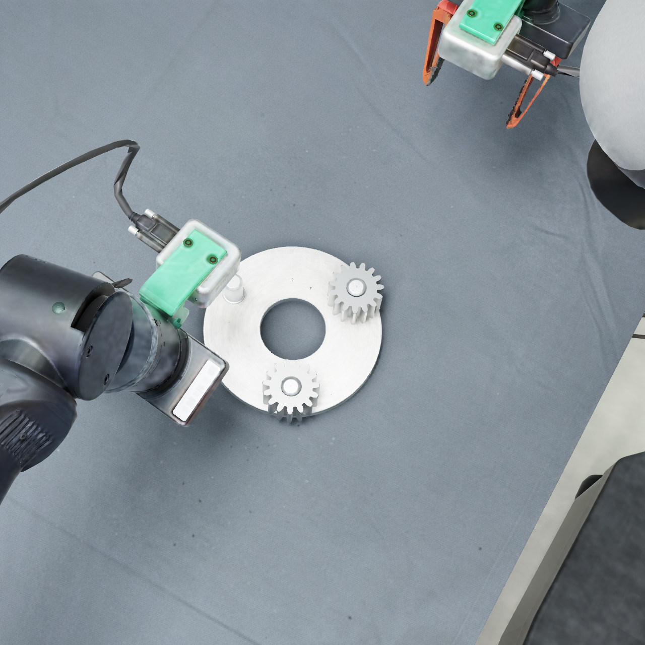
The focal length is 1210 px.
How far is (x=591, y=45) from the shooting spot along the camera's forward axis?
14.21 inches

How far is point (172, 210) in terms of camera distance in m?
0.968

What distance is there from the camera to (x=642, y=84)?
339 mm

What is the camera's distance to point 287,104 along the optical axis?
100.5 centimetres

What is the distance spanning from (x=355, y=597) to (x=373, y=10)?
19.51 inches

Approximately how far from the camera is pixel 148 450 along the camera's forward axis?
0.901 m

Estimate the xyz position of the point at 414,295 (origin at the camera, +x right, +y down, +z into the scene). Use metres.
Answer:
(0.072, -0.021, 0.952)

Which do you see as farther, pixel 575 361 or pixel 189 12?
pixel 189 12

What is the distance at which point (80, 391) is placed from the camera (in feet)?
2.019

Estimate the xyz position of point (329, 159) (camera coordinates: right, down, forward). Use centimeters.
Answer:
(0.6, -13.3, 99.0)

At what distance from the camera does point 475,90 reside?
1.017m

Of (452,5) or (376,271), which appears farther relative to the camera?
(376,271)

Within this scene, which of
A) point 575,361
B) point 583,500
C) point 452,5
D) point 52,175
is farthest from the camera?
point 583,500

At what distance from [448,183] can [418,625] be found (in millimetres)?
353

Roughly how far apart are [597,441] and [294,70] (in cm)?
102.2

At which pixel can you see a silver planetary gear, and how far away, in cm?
[305,396], 88.6 cm

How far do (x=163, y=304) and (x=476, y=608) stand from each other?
1.068ft

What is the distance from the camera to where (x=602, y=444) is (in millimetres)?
1847
